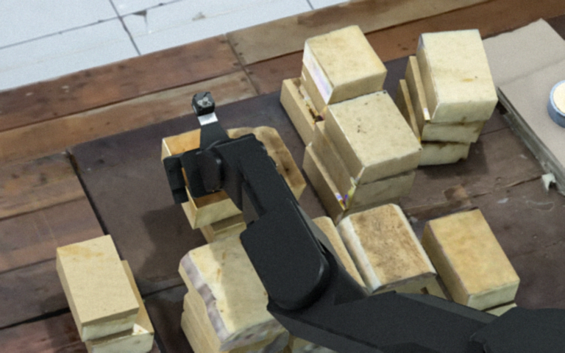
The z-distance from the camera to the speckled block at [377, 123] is 295 centimeters.
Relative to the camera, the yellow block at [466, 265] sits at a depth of 280 centimeters.
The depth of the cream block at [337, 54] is 303 centimeters.
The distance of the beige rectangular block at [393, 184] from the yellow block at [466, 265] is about 22 centimeters.
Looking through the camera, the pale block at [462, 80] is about 302 centimeters away.
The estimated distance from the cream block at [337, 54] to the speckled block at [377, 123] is 14 centimeters.
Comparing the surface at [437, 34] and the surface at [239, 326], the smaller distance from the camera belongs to the surface at [239, 326].
